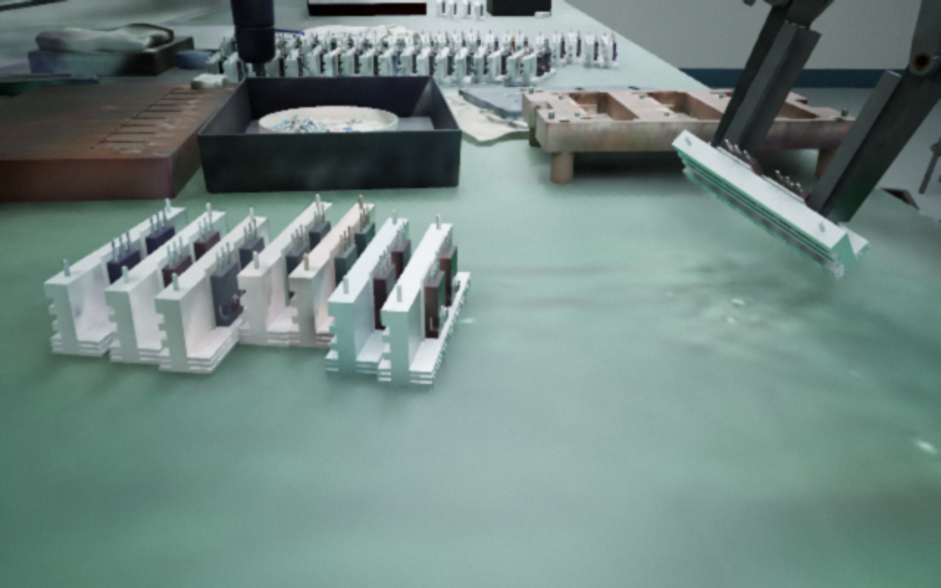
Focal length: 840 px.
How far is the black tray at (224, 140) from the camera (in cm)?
49.0
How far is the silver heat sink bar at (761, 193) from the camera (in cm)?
37.4
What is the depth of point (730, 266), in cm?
39.7
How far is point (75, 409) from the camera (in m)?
0.27
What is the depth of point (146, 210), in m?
0.47
